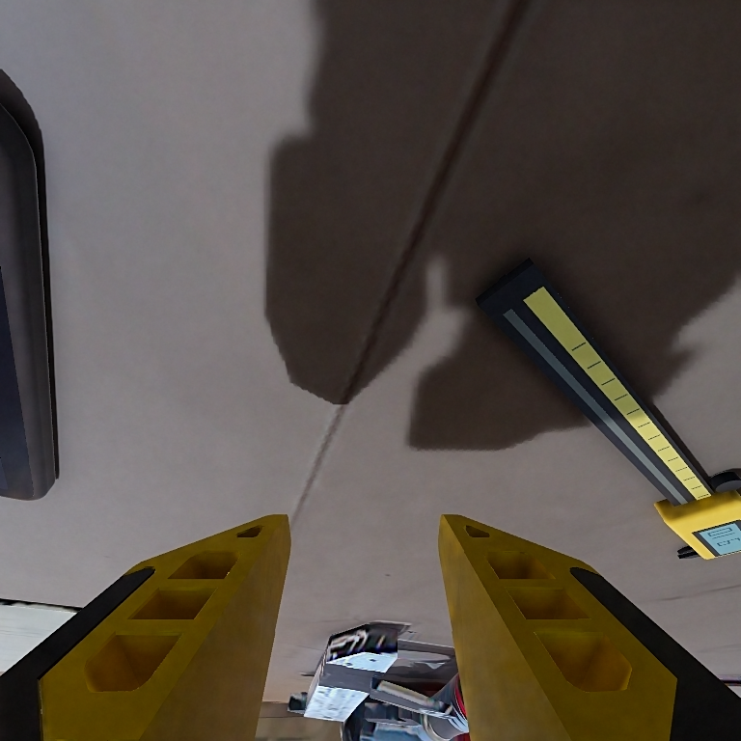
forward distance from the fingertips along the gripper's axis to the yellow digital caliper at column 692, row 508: 42 mm.
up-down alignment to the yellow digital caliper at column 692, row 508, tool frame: 34 mm down.
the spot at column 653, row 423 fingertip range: 106 mm.
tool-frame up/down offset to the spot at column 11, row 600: 197 mm down.
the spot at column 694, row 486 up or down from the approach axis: Down.
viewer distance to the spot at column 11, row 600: 281 mm.
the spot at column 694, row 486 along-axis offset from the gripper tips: 40 mm.
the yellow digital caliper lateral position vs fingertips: 145 mm right.
